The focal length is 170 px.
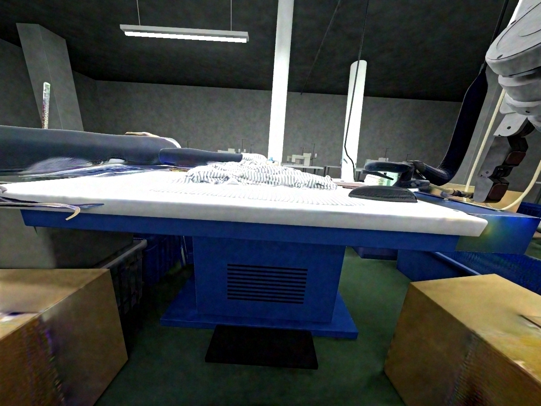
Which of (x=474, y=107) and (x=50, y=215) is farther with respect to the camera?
(x=474, y=107)

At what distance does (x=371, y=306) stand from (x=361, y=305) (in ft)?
0.211

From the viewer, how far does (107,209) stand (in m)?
0.415

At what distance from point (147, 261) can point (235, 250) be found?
0.696 m

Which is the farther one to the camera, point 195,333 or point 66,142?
point 195,333

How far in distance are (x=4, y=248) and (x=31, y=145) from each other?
14.54 inches

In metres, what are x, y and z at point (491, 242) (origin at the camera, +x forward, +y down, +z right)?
(0.474, 0.109, 0.611)

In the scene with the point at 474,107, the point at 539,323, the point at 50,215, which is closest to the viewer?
the point at 50,215

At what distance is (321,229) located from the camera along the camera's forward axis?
455 mm

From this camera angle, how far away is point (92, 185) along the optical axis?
0.522 meters

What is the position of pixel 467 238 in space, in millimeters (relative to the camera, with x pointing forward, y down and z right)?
(470, 97, 542)

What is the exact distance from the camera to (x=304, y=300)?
90.1 cm

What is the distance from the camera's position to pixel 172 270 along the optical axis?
135.5 cm

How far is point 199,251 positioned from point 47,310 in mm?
457

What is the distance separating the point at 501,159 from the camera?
0.318 meters

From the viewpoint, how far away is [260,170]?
75.3cm

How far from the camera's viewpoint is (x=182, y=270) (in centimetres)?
136.2
